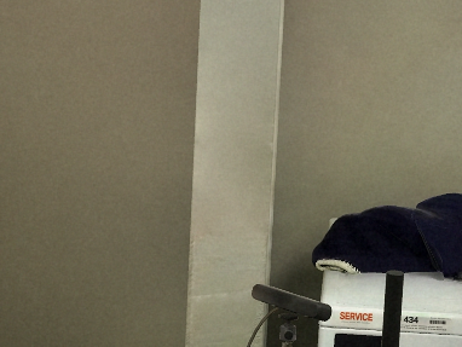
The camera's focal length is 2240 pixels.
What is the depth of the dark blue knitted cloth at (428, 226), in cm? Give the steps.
Actual span ≈ 14.7 cm
Edge pixels: (428, 198), (428, 271)
Span in pixels = 271 - 198 = 73 px
Depth = focal length · actual span / span in pixels = 2240 · 14.7 / 73 = 451.1 cm
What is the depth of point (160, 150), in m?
4.930
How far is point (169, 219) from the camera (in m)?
4.962
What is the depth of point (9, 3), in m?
4.870
